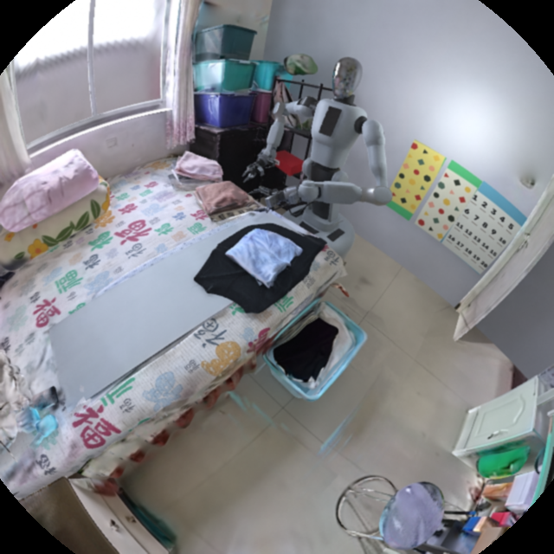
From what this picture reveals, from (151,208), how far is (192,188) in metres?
0.330

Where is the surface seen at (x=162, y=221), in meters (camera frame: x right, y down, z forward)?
(-0.655, -0.319, 1.214)

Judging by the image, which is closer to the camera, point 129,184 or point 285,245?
point 285,245

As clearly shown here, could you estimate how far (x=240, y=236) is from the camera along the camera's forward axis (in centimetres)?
119.3

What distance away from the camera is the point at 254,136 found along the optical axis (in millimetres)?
1770

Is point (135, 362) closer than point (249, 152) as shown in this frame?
Yes

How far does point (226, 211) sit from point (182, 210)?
27.4cm

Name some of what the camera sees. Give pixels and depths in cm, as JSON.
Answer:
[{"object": "black garment", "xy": [318, 347], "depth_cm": 105.8}, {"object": "light blue folded garment", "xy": [269, 254], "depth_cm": 108.5}, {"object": "pink folded quilt", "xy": [64, 182], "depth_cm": 87.9}, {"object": "grey board", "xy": [81, 351], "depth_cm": 67.4}, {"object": "floral folded quilt", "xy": [98, 202], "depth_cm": 111.9}]

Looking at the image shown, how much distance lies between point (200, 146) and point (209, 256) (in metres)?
1.275

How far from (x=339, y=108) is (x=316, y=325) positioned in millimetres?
1113

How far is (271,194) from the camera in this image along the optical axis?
1.075 metres

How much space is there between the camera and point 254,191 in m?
1.082

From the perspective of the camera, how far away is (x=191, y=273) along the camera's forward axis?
3.290 ft

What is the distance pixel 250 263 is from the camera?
1.020m

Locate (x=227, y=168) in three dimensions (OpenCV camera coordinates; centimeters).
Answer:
(-41.9, -91.4, 181.4)

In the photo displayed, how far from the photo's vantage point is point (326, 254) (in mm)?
1192

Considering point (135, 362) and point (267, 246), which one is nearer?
point (135, 362)

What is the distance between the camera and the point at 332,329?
3.707 feet
